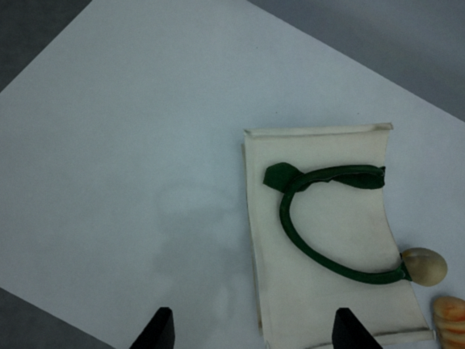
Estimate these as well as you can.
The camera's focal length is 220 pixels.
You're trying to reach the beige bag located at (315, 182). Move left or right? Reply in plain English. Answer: Should be right.
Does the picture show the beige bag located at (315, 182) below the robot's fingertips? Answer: No.
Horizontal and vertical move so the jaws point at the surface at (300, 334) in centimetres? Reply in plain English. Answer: Correction is 6.5 cm right and 17.9 cm down.
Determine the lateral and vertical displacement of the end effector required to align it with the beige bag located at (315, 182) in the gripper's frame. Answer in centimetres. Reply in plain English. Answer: Move 10.1 cm right and 1.4 cm down.
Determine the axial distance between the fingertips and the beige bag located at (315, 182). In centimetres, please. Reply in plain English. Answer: The beige bag located at (315, 182): 23.9 cm.
